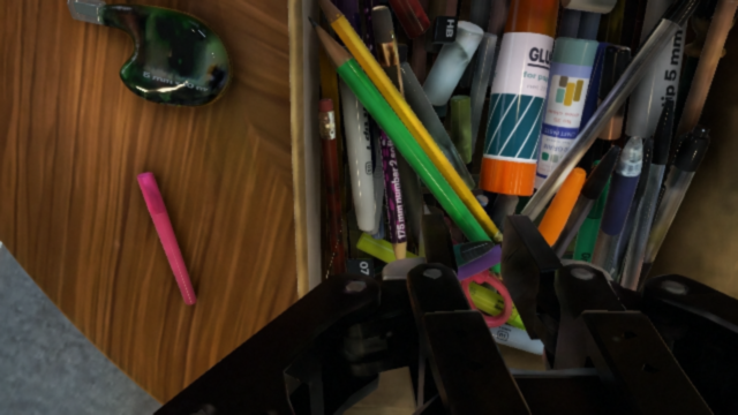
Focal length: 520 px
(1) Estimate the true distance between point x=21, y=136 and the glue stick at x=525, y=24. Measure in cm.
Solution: ~28.2 cm.
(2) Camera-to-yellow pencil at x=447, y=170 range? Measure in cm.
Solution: ~25.2 cm.
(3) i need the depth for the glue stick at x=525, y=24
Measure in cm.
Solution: ~24.9 cm.
